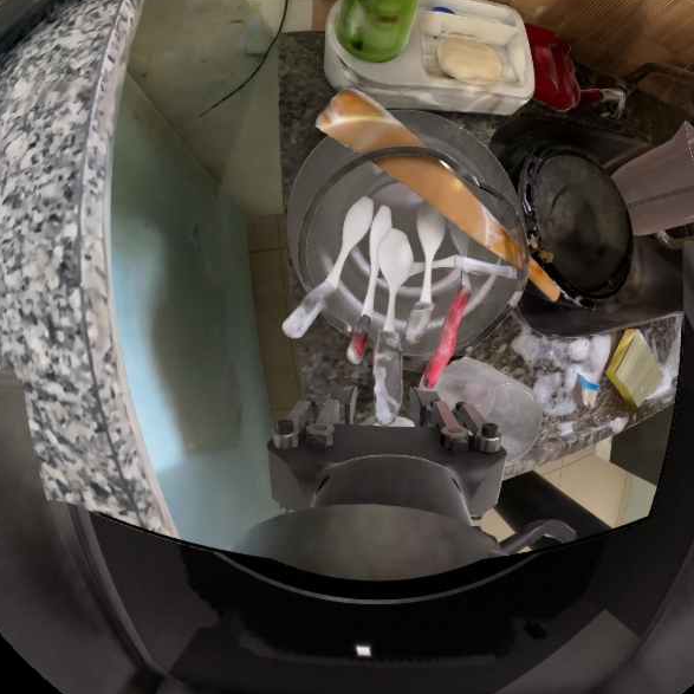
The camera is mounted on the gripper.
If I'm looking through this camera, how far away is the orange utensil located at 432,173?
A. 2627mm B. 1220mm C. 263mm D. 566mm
C
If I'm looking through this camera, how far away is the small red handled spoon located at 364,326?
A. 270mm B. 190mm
A
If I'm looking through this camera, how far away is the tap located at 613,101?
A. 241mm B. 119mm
A
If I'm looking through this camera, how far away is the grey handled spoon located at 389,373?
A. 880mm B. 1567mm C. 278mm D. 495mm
C
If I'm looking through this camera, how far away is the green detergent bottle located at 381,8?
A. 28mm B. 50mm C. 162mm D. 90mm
C
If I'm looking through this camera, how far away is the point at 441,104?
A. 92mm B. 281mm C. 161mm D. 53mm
B
